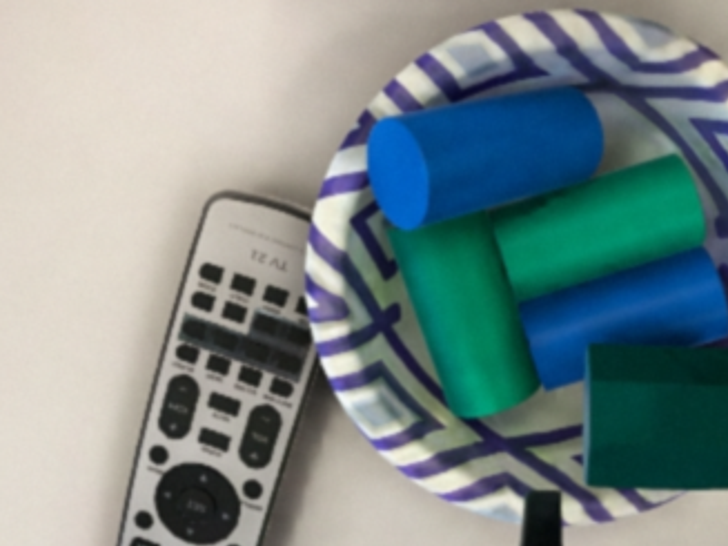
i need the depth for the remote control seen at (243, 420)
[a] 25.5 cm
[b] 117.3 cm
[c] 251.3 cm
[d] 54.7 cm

a

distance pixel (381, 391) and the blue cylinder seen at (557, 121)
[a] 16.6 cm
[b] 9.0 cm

b

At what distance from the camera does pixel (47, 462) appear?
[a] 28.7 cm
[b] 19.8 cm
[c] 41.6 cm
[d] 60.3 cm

a

